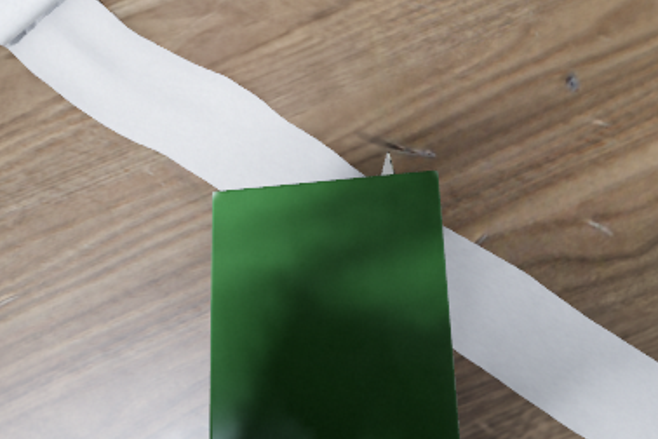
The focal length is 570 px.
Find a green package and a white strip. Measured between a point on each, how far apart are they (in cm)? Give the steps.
Green package: at (375, 384), depth ≈ 12.8 cm
White strip: at (28, 25), depth ≈ 28.4 cm
Difference in the image plane ≈ 19.6 cm
Depth difference = 28.4 - 12.8 = 15.6 cm
Distance = sqrt(difference in the image plane^2 + depth difference^2) = sqrt(19.6^2 + 15.6^2) = 25.1 cm
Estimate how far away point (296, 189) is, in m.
0.137
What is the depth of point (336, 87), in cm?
29.0
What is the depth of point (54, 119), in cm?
28.1
